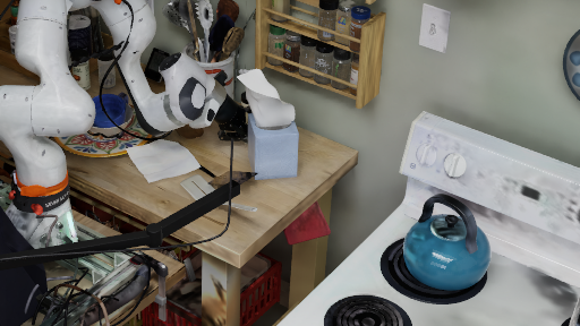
- How far would I have to move to get from the red crate seen at <263, 302> to pixel <573, 192> in a straight line?
- 1.11 m.
- Estimate the camera's range to the white napkin seen at <160, 166>.
- 2.78 m.
- Can you tell me whether the blue kettle seen at <449, 257> or the red crate seen at <263, 302> is closer to the camera?
- The blue kettle.
- How far is the wooden spice shelf seen at <263, 20> from me, looking through this camera?
- 2.76 m.
- Give the depth of pixel <75, 164> relative to the camera.
- 2.78 m.
- How far away does pixel <573, 192> sit from the point where this was shot?
- 2.39 m.
